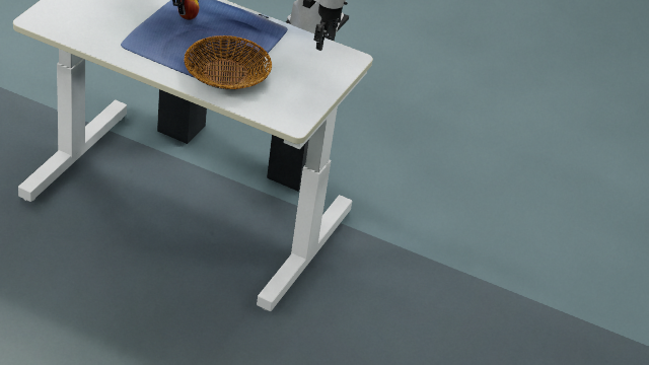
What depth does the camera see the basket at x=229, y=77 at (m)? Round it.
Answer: 4.5
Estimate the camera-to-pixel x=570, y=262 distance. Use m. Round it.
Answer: 5.1
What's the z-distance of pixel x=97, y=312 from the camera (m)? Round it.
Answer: 4.7
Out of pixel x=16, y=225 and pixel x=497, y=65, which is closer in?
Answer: pixel x=16, y=225
